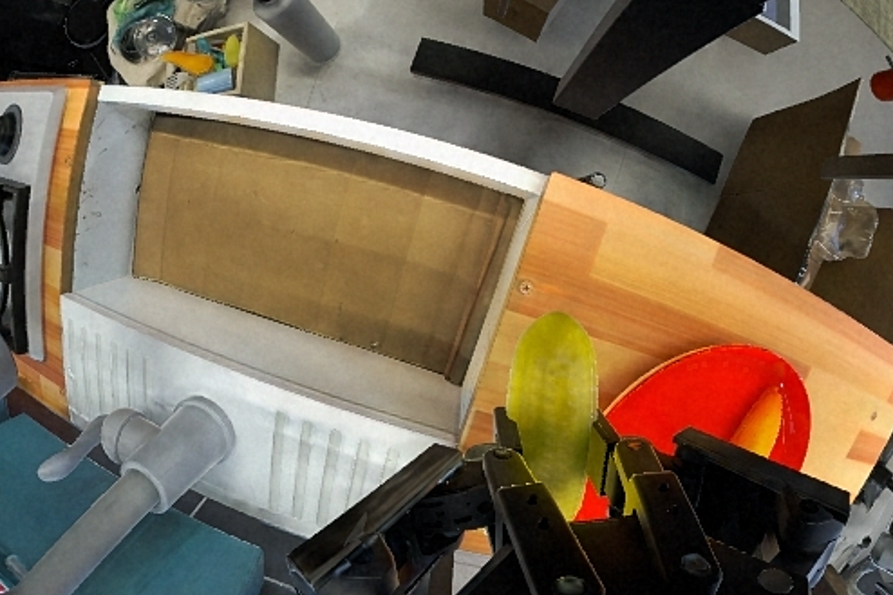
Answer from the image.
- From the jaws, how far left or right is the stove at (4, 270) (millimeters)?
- 378mm to the left
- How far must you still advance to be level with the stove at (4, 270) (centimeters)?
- 2.4cm
